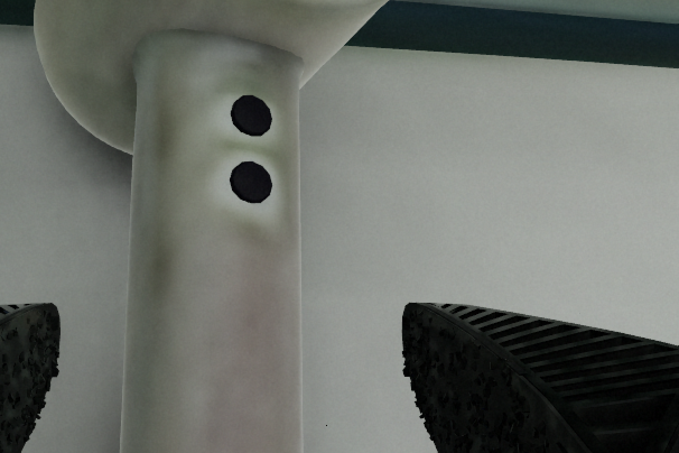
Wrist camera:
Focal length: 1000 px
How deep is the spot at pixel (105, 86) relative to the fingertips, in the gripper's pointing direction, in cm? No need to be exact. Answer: In the gripper's forward direction, the gap from the tips to the spot at pixel (105, 86) measures 11 cm.
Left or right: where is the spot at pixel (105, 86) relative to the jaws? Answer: Compared with the jaws, the spot at pixel (105, 86) is off to the left.
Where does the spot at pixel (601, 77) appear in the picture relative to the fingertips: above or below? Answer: The spot at pixel (601, 77) appears above the fingertips in the picture.
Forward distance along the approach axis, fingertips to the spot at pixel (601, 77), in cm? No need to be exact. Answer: Along where the gripper points, the separation between its tips and the spot at pixel (601, 77) is 21 cm.
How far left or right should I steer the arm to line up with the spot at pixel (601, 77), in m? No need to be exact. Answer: The TCP must translate sideways to align with the spot at pixel (601, 77), by 0.13 m to the right.
